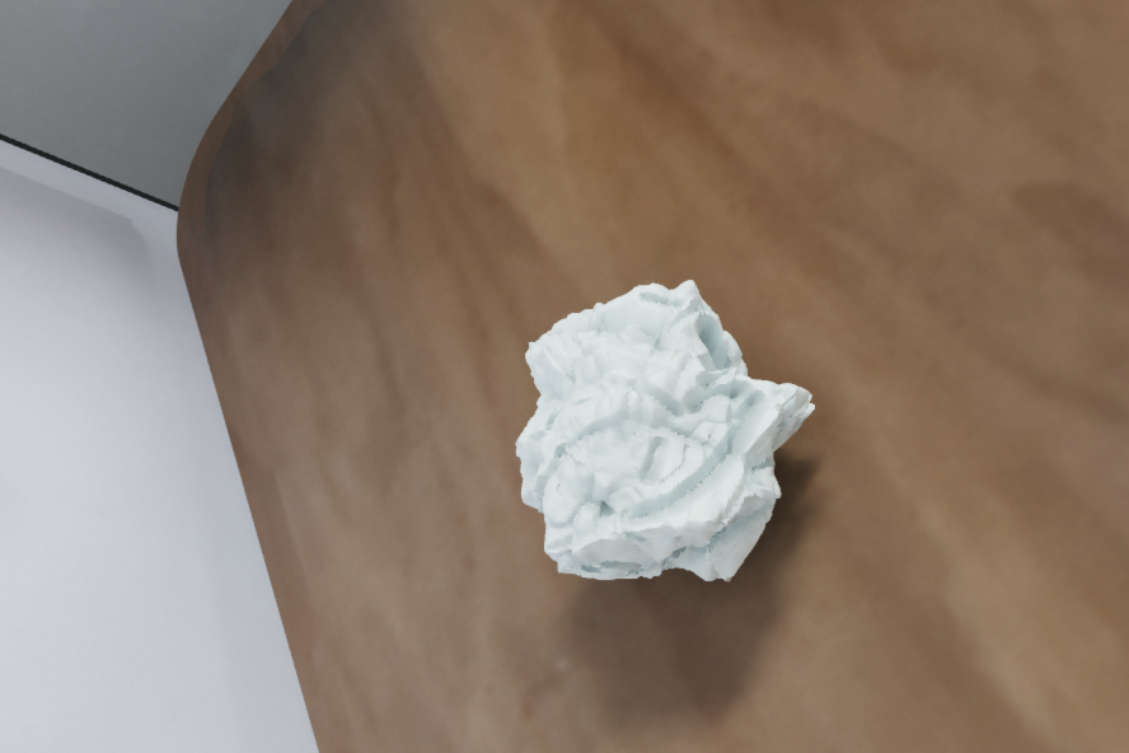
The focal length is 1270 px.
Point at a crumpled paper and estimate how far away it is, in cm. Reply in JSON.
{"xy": [643, 378], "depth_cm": 26.3}
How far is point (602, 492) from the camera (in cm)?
26.4
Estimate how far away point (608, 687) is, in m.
0.339
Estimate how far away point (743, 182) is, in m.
0.349
